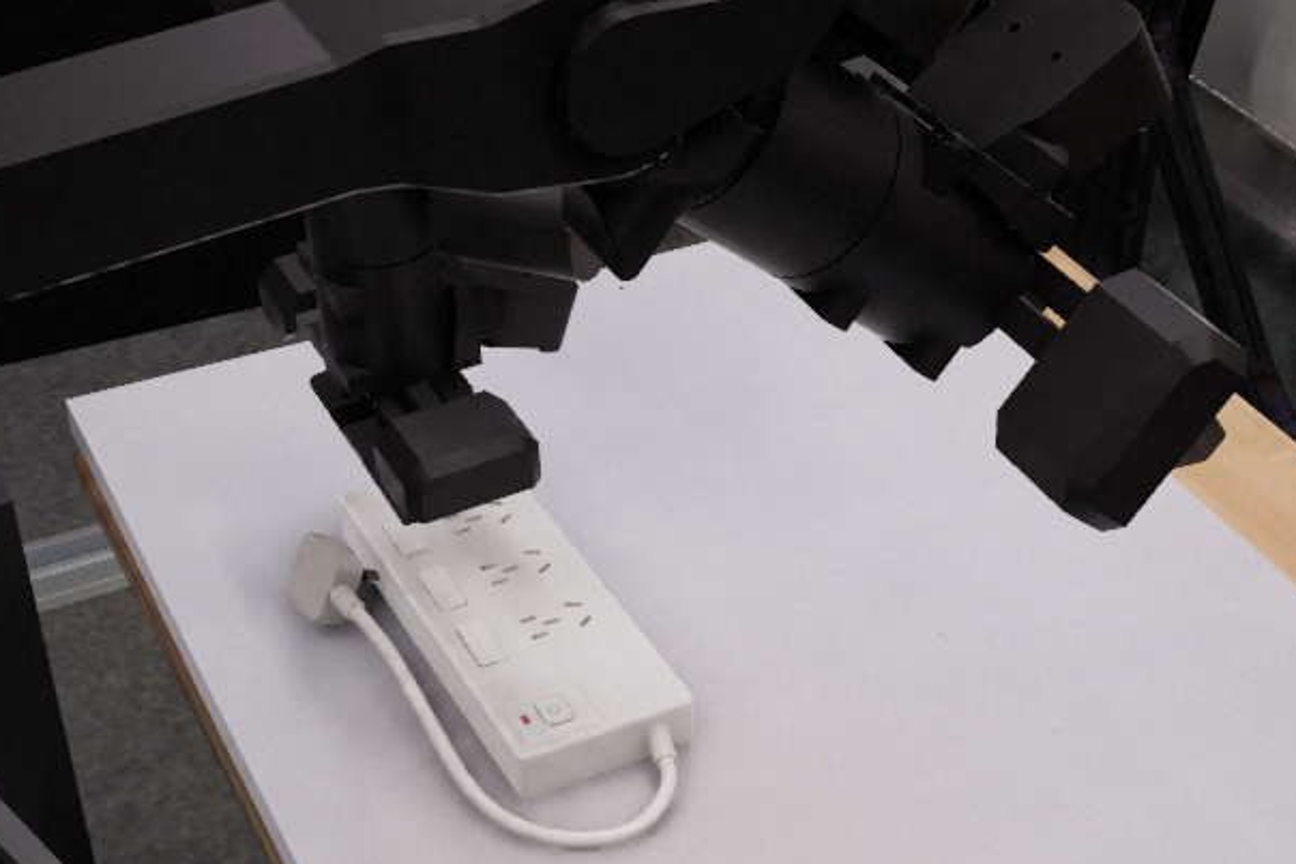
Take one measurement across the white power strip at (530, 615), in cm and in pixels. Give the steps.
Real size ≈ 9.0 cm
Endpoints: (439, 677), (594, 572)
Size in the image = √((594 - 439)² + (677 - 572)²) = 187 px
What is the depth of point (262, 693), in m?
1.022
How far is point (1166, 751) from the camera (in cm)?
99.0
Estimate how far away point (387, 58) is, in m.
0.506
